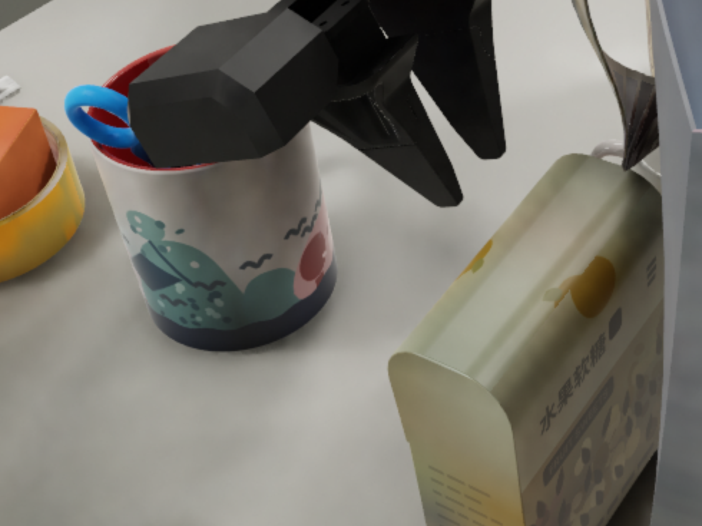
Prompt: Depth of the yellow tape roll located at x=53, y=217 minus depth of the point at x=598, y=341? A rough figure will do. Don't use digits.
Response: Twenty centimetres.

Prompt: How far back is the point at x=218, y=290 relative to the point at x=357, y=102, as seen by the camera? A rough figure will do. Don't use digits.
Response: Eight centimetres.

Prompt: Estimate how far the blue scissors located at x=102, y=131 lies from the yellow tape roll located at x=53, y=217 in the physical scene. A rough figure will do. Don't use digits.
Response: Eleven centimetres.

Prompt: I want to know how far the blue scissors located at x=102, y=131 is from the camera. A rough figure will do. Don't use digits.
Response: Fifty-six centimetres.

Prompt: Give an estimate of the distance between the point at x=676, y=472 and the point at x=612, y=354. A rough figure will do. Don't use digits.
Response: Fourteen centimetres.

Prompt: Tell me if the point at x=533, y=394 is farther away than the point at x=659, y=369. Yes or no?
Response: No.

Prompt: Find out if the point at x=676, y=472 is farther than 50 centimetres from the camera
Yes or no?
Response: No.

